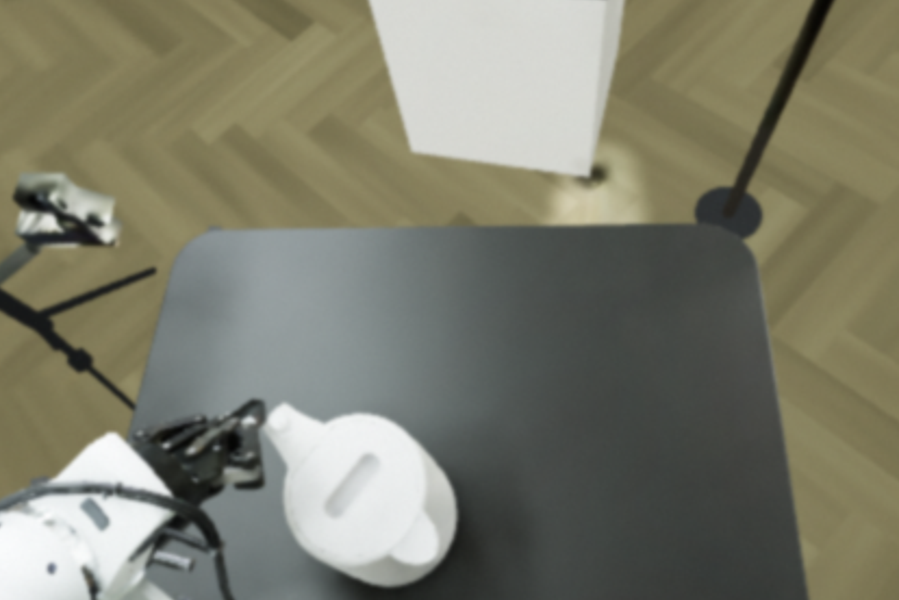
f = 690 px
- What does the white electric kettle seen at column 394, row 516 measure across? [centimeters] Number only.
= 12.1
- Looking at this photo, what's the depth of the white electric kettle seen at column 394, row 516? [centimeters] Number only.
= 54.5
